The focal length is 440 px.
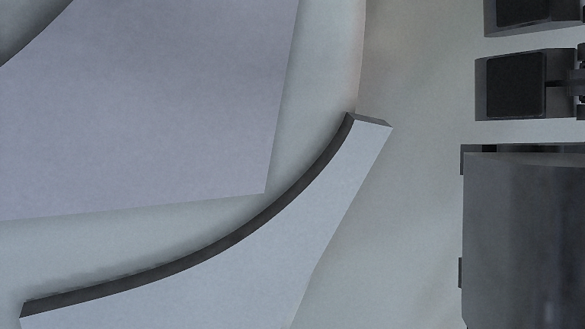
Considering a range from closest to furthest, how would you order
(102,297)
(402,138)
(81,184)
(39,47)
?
1. (39,47)
2. (81,184)
3. (102,297)
4. (402,138)

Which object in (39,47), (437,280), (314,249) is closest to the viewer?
(39,47)

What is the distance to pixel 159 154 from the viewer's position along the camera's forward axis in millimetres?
182

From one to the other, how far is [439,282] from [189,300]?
0.726ft

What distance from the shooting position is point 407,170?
29.7 centimetres

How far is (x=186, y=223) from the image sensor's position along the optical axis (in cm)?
21.3

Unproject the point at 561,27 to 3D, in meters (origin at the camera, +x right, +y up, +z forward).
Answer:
(0.091, 0.046, 0.151)

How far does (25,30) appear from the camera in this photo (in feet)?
0.516

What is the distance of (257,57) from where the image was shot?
0.175m

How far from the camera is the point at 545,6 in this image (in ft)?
0.448

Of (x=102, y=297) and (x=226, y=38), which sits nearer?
(x=226, y=38)

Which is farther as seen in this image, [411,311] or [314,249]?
[411,311]

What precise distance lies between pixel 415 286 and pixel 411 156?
0.400ft

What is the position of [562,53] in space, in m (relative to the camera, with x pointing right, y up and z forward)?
(0.088, 0.036, 0.144)

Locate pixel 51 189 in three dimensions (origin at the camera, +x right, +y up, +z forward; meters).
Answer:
(-0.096, -0.010, 0.176)

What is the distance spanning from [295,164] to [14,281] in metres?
0.139

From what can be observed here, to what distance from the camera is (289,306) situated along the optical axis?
0.244m

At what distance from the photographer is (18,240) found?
0.193 meters

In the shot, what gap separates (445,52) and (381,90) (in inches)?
1.74

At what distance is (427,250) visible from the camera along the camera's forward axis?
13.34 inches

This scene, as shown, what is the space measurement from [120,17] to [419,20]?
16.4 centimetres

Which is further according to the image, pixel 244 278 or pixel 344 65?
pixel 244 278

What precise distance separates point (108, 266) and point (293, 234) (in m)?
0.090
